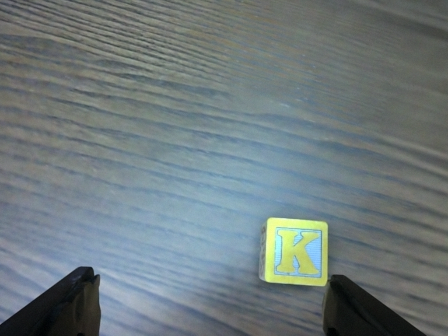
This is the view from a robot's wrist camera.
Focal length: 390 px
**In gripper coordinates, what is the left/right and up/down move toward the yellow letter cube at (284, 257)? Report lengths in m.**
right by 0.032 m, then down by 0.047 m

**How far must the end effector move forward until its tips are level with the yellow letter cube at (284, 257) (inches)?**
2.8 in

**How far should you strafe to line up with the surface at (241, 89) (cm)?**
right by 1.5 cm

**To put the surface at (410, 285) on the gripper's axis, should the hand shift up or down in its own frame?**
down

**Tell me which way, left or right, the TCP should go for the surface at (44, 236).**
left

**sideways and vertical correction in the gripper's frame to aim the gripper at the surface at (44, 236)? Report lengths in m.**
left by 0.095 m, then down by 0.057 m

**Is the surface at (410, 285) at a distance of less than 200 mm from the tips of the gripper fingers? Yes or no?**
yes

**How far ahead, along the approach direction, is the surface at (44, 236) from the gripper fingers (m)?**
0.102 m

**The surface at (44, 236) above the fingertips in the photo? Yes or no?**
yes

